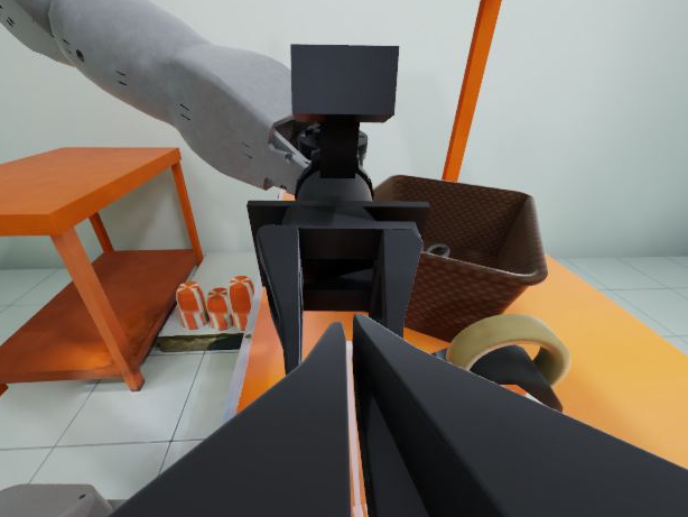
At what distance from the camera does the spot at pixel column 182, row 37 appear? ~10.4 inches.
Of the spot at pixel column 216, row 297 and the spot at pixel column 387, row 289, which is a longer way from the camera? The spot at pixel column 216, row 297.
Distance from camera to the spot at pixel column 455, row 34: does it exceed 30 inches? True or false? True.
